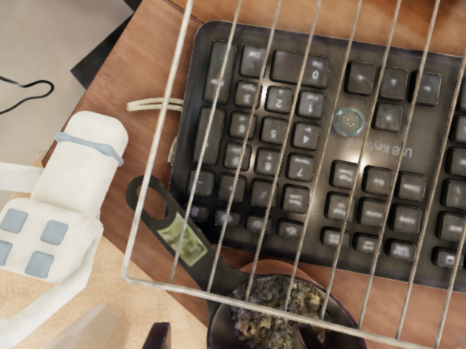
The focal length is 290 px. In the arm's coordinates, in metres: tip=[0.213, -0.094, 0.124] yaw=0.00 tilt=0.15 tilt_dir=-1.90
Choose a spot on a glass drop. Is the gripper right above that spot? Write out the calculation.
Glass drop: at (353, 122)
Where the gripper would land: (232, 278)
Gap right in the picture ≈ 0.067 m
Gap up in the picture ≈ 0.085 m
Picture right, in the arm's axes = (cos(yaw), sin(yaw)) = (cos(0.00), sin(0.00)) = (1.000, 0.000)
Picture up, in the arm's axes = (-sin(yaw), cos(yaw)) = (0.000, 1.000)
Move = gap right × picture right + gap up × picture up = 0.067 × (1.000, 0.000) + 0.085 × (0.000, 1.000) = (0.067, 0.085) m
Goal = tip + move = (0.213, -0.094) + (0.067, 0.085) = (0.280, -0.009) m
Length of the move = √(0.067² + 0.085²) = 0.108 m
Lined up (within 0.02 m)? 0.108 ≥ 0.02, so no
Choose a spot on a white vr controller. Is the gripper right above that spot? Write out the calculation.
White vr controller: at (61, 198)
Where the gripper would land: (232, 278)
Gap right in the picture ≈ -0.087 m
Gap up in the picture ≈ 0.046 m
Picture right, in the arm's axes = (cos(yaw), sin(yaw)) = (cos(0.00), sin(0.00)) = (1.000, 0.000)
Picture up, in the arm's axes = (-sin(yaw), cos(yaw)) = (0.000, 1.000)
Move = gap right × picture right + gap up × picture up = -0.087 × (1.000, 0.000) + 0.046 × (0.000, 1.000) = (-0.087, 0.046) m
Goal = tip + move = (0.213, -0.094) + (-0.087, 0.046) = (0.126, -0.048) m
Length of the move = √((-0.087)² + 0.046²) = 0.098 m
Lined up (within 0.02 m)? 0.098 ≥ 0.02, so no
